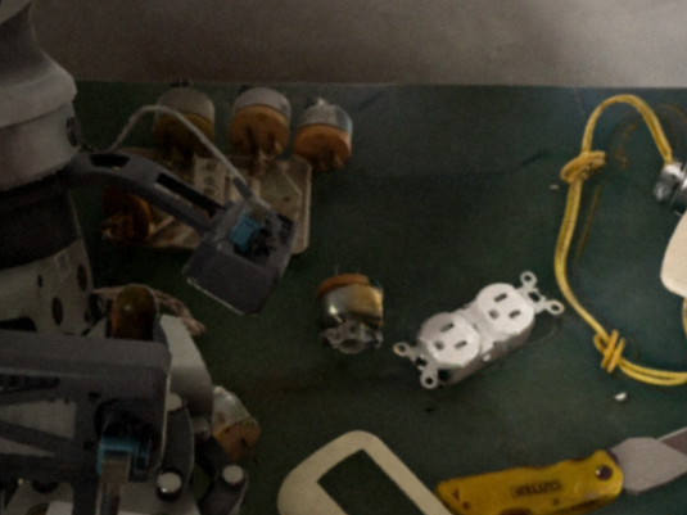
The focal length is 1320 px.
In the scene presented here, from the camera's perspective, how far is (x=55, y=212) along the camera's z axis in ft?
1.876

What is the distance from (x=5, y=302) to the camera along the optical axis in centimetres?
55.9

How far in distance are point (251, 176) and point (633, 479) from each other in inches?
11.23

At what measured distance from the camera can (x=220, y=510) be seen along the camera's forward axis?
1.527ft

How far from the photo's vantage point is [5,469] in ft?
1.238

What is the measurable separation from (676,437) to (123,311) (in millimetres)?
355

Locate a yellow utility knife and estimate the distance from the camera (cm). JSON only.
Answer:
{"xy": [647, 473], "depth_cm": 70.1}

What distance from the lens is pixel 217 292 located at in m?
0.569

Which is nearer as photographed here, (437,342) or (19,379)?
(19,379)

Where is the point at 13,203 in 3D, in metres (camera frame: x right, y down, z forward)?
(-0.138, -0.023, 0.555)

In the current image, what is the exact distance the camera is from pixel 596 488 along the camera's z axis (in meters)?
0.687

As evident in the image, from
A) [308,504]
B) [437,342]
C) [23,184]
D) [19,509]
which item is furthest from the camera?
[437,342]

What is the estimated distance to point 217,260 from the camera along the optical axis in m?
0.564

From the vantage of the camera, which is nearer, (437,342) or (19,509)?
(19,509)

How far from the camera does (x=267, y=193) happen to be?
2.610ft

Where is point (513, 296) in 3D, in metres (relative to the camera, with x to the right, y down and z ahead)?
(0.096, 0.022, 0.746)

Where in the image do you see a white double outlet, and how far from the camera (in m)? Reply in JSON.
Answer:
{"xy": [480, 326], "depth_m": 0.735}

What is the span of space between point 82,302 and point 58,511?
0.585ft

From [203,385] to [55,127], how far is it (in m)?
0.144
